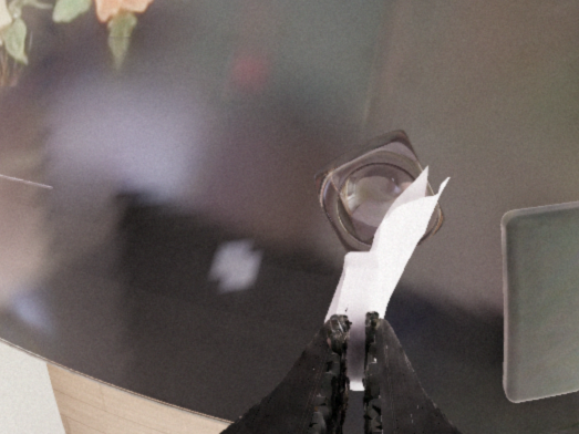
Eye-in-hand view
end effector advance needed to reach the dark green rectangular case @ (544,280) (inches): 6
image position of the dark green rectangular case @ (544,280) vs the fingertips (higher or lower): higher
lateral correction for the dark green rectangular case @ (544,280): right
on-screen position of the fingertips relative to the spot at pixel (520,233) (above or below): below
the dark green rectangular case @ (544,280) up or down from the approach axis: down
